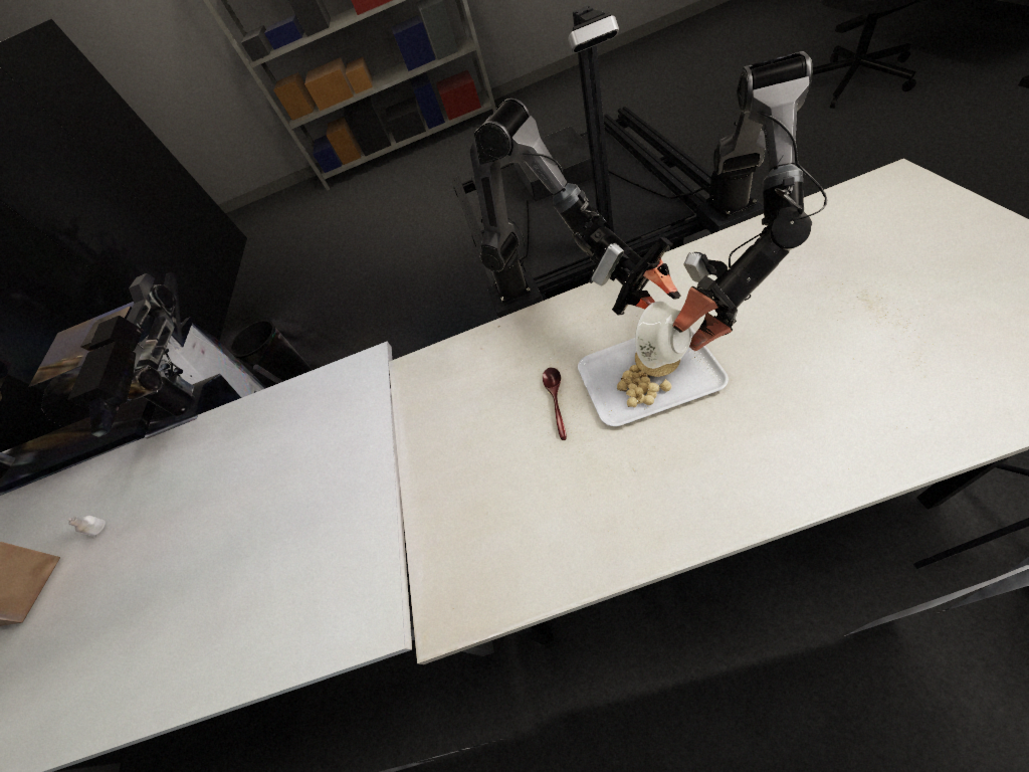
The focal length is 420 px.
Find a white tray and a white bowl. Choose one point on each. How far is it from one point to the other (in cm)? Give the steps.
White tray: at (602, 370), depth ≈ 92.0 cm
White bowl: at (657, 337), depth ≈ 75.0 cm
Difference across the image ≈ 8.2 cm
Depth difference = 92.0 − 75.0 = 17.0 cm
Distance = √(difference across the image² + depth difference²) = √(8.2² + 17.0²) = 18.9 cm
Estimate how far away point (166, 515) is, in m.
1.013
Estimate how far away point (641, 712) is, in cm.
115.7
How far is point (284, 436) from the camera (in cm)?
106.2
